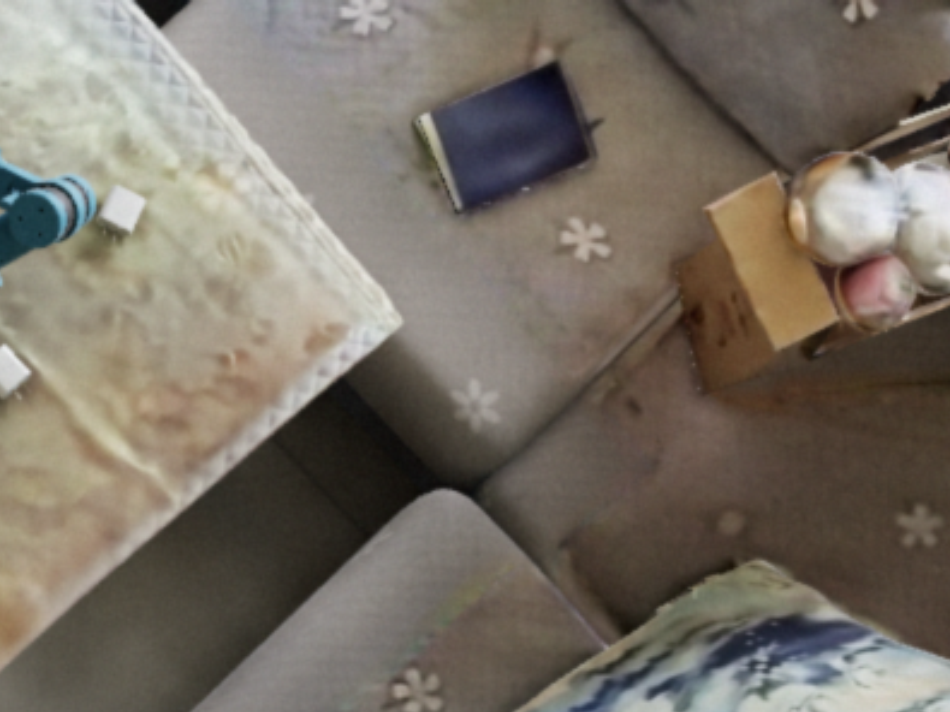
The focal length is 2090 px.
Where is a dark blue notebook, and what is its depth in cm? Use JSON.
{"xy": [518, 140], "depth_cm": 282.0}
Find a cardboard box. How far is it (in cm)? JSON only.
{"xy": [818, 260], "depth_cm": 251.6}
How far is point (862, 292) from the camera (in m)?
2.488
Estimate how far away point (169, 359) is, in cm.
236.6
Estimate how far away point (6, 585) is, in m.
2.294
